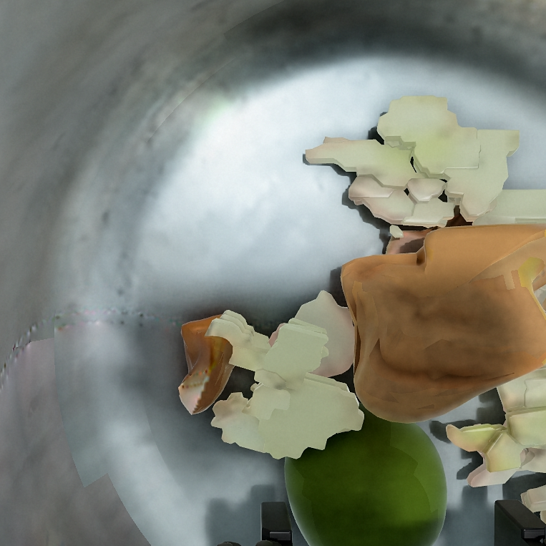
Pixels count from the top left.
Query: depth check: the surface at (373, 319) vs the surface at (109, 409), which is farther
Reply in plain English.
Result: The surface at (109, 409) is more distant.
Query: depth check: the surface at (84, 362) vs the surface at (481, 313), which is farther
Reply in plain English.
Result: The surface at (84, 362) is more distant.
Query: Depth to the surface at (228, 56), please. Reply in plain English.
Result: 19.5 cm or so.
